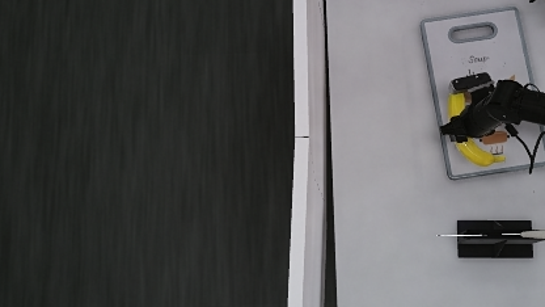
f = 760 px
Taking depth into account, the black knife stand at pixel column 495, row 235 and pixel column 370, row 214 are 0.27 m apart.
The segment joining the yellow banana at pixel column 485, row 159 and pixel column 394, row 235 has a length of 0.25 m.
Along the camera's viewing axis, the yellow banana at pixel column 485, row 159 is 1.54 m out.
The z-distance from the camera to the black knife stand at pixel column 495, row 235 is 1.53 m.
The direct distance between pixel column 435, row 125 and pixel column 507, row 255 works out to 0.32 m.
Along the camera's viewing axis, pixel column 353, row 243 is 1.62 m out.
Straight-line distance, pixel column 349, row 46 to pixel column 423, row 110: 0.22 m.
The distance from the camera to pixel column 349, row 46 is 1.70 m.
